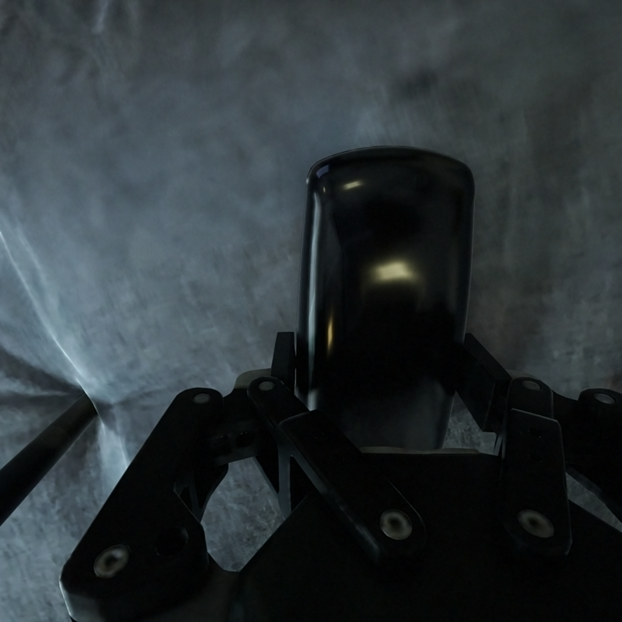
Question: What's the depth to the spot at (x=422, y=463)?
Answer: About 91 mm

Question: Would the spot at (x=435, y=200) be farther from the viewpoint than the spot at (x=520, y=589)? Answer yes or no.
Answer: Yes

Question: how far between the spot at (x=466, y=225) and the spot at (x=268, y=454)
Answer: About 97 mm

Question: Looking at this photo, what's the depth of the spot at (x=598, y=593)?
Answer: About 64 mm

